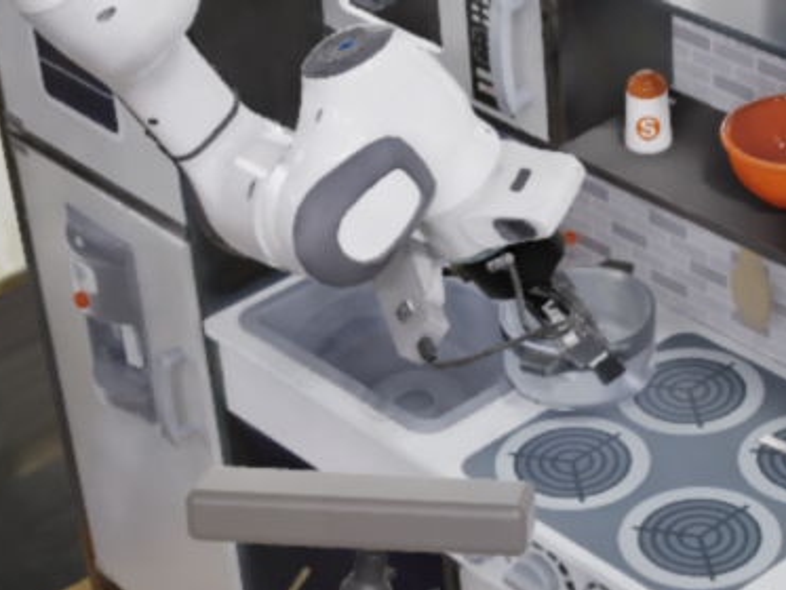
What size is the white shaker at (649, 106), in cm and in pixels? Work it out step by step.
True size ≈ 6.3 cm
Edges: (649, 70), (649, 153)
Size in pixels = 153 - 70 = 83 px
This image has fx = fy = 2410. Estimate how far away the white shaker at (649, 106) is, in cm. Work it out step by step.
Distance from the camera = focal length · true size / size in pixels = 2410 · 6.3 / 83 = 182.9 cm
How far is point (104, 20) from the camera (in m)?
1.49
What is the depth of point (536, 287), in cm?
173.1
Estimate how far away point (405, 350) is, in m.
1.69
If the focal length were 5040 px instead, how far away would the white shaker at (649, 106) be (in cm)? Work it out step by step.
Distance from the camera = focal length · true size / size in pixels = 5040 · 6.3 / 83 = 382.6 cm
